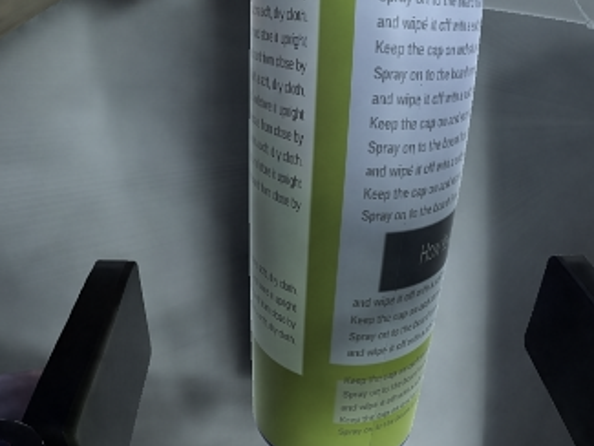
How far from the camera would you say the green spray bottle at (x=350, y=196) is?
(A) 20.1cm
(B) 10.3cm
(C) 76.2cm
(D) 39.1cm
Answer: (B)
Of pixel (x=190, y=66) and pixel (x=269, y=41), which is a longer way from the camera?
(A) pixel (x=190, y=66)
(B) pixel (x=269, y=41)
Answer: (A)
I'm trying to tell which is farther from the camera, pixel (x=269, y=351) or pixel (x=190, y=388).
(A) pixel (x=269, y=351)
(B) pixel (x=190, y=388)
Answer: (B)
Report the depth value at pixel (x=366, y=211).
(A) 2.6cm
(B) 4.2cm
(C) 10.4cm
(D) 6.6cm
Answer: (C)
What's the camera's distance to pixel (x=459, y=70)?
(A) 79.8cm
(B) 19.6cm
(C) 9.7cm
(D) 39.6cm
Answer: (C)
